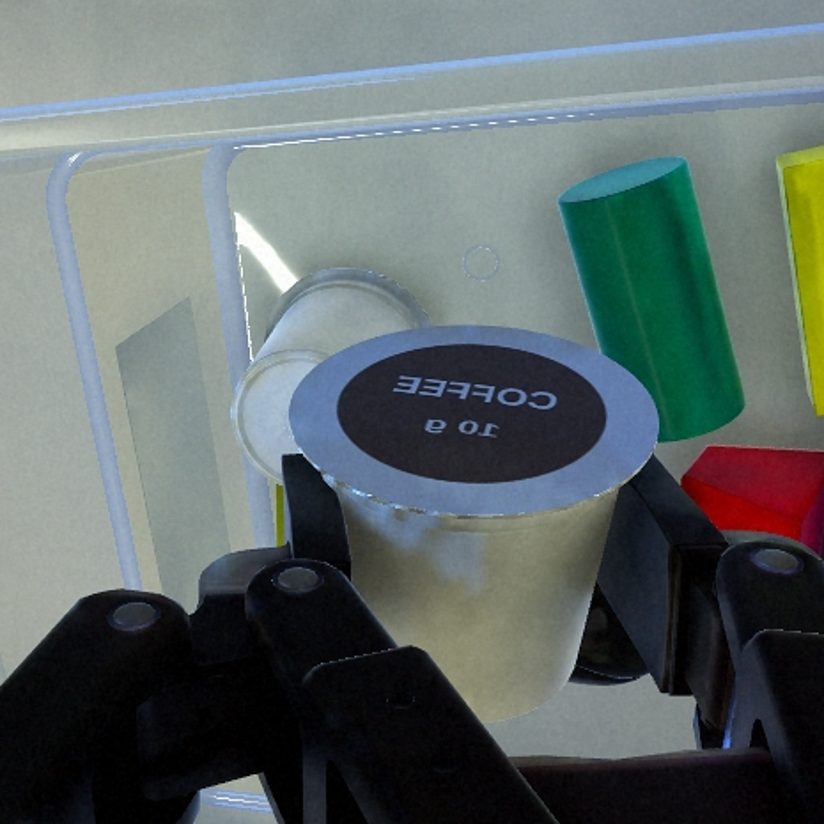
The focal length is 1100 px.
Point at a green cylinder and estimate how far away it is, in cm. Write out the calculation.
Position in the image: (638, 209)
Edges: (618, 166), (686, 439)
Size in the image = sqrt((686 - 618)^2 + (439 - 166)^2) = 281 px
Real size ≈ 6.4 cm
Depth = focal length * real size / size in the image = 1100 * 6.4 / 281 = 25.1 cm
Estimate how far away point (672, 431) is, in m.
0.250
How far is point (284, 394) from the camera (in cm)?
25.5
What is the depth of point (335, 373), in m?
0.168
